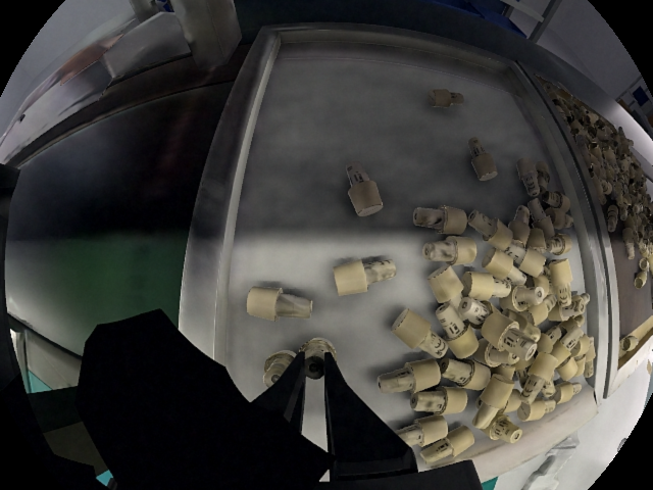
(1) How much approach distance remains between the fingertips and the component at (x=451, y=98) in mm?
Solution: 151 millimeters or so.
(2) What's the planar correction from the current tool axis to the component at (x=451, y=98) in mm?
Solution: Translate 137 millimeters right and 173 millimeters up.
